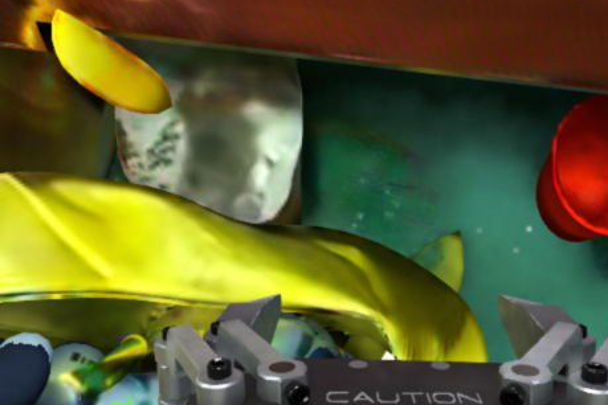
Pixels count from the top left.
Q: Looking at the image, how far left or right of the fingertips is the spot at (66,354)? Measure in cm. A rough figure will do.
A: Should be 30 cm to the left.
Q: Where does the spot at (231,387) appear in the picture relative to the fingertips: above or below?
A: The spot at (231,387) appears below the fingertips in the picture.
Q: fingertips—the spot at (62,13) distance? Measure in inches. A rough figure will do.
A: Around 13 in, I'd say.
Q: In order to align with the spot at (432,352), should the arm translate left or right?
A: Right, no doubt.
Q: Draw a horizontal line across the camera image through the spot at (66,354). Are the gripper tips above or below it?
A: In the camera image, the gripper tips are above the spot at (66,354).
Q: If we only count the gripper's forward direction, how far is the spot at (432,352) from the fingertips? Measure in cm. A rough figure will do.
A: 30 cm ahead.
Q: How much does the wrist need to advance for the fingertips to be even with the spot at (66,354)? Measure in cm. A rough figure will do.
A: Close to 28 cm.
